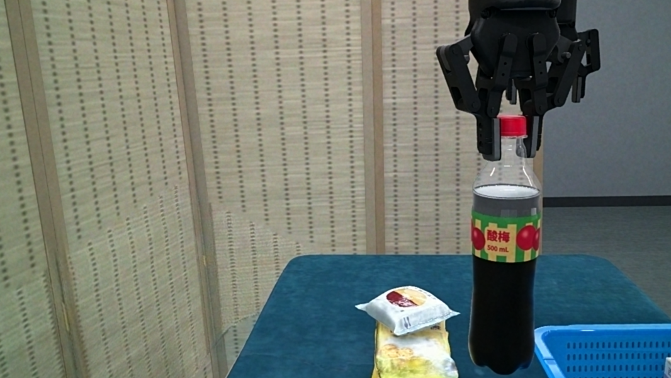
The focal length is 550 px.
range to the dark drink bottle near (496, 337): 0.5 meters
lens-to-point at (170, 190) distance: 1.4 meters
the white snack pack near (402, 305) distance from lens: 0.7 meters
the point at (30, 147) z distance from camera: 1.0 meters
